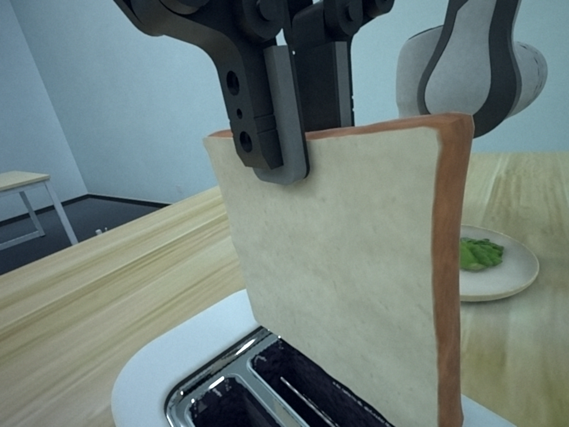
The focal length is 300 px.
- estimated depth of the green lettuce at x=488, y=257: 48 cm
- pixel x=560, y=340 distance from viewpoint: 34 cm
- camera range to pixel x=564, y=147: 140 cm
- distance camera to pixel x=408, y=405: 10 cm
